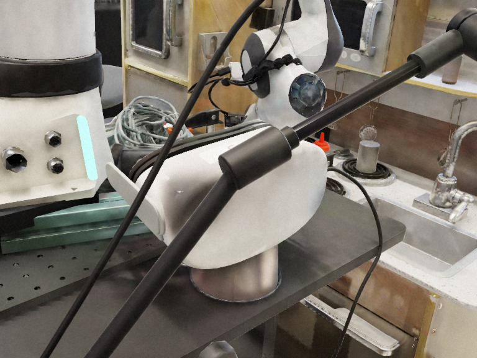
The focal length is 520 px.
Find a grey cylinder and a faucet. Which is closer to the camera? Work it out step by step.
Grey cylinder: pixel (365, 154), depth ≈ 112.5 cm
Faucet: pixel (456, 137), depth ≈ 96.1 cm
Depths: 96.1 < 112.5
Answer: faucet
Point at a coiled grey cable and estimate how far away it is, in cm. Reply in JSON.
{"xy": [130, 112], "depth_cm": 81.2}
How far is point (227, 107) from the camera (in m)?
1.21
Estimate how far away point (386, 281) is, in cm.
85.3
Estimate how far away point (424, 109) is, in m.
1.12
